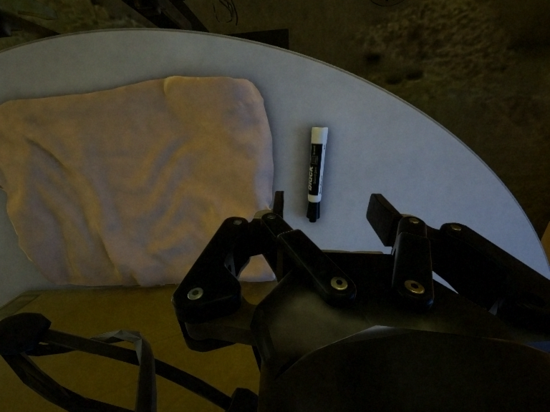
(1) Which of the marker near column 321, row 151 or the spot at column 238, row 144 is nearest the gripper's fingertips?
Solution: marker near column 321, row 151
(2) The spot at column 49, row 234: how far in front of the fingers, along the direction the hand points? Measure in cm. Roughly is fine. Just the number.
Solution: 9
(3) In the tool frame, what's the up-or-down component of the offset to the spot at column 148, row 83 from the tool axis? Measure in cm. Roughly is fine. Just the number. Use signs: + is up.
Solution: 8
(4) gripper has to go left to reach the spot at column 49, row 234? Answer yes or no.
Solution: Yes.
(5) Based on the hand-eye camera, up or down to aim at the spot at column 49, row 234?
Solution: down
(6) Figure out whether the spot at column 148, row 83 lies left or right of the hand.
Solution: left
